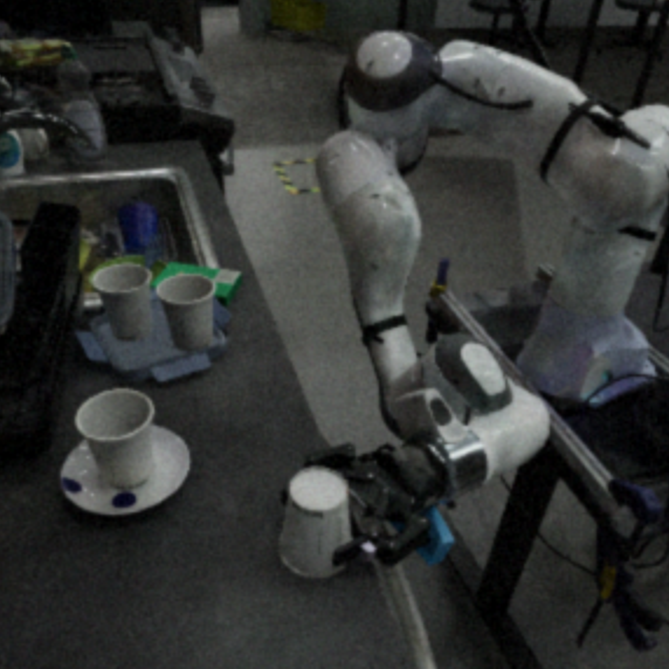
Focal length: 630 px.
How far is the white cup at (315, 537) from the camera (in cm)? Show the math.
Real size: about 11.2 cm
Edges: (315, 467), (315, 577)
Apparent size = 577 - 467 = 110 px
Depth = focal length * real size / apparent size = 630 * 11.2 / 110 = 64.1 cm
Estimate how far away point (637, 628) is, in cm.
79.9
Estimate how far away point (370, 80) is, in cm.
77.0
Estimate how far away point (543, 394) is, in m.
0.98
